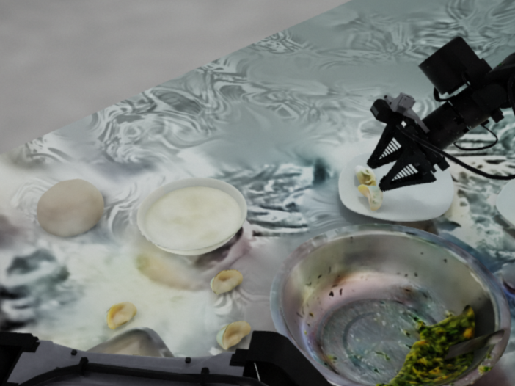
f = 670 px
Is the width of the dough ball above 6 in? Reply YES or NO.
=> NO.
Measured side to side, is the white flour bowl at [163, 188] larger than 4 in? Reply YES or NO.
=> YES.
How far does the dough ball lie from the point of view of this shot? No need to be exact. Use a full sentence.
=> From the viewpoint of this photo, the dough ball is 46 in away.
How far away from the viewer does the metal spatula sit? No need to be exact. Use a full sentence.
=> Relative to the camera, the metal spatula sits at a depth of 34 in.
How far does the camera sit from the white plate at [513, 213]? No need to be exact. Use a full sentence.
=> The distance from the camera to the white plate at [513, 213] is 42 in.
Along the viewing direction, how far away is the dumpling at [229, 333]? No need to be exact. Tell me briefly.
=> The depth at the dumpling at [229, 333] is 37 in.
